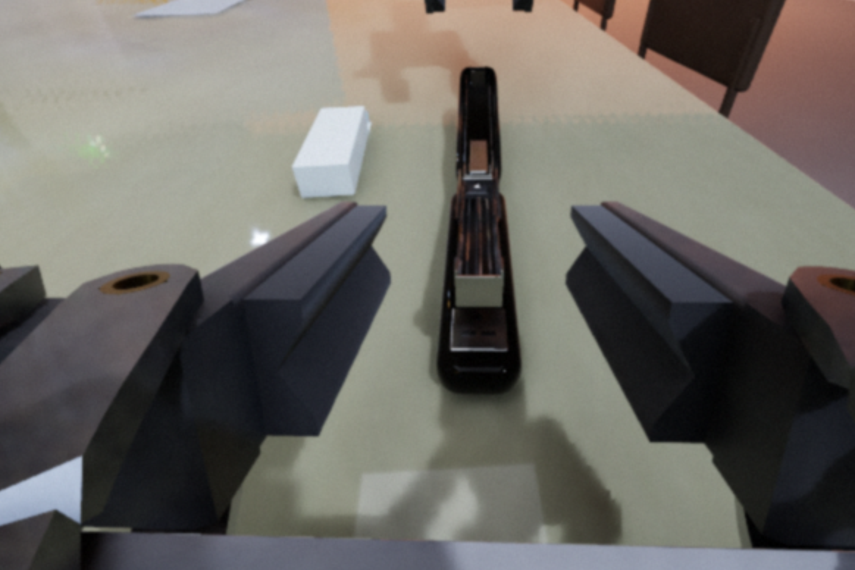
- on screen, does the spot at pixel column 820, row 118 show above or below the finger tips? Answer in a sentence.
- The spot at pixel column 820, row 118 appears above the finger tips in the image.
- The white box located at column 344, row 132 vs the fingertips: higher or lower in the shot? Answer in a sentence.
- In the shot, the white box located at column 344, row 132 appears higher than the fingertips.
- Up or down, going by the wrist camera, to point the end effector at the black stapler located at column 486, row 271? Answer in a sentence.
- The gripper should go down.
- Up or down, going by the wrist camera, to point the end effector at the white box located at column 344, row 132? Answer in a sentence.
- The gripper should go up.
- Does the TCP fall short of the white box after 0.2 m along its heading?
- No
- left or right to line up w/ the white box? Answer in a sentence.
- Pretty sure it's left.
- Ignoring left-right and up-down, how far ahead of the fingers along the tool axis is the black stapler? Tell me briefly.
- 0.027 m forward.
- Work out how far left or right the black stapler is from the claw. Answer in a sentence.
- I'd say 0.004 m right.
